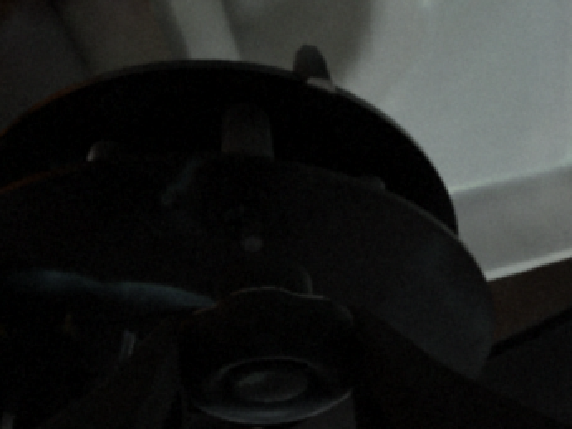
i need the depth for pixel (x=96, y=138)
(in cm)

18.0

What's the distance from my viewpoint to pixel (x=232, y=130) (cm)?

16.4

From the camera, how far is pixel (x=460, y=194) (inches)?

20.5

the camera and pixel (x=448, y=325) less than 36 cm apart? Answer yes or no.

yes

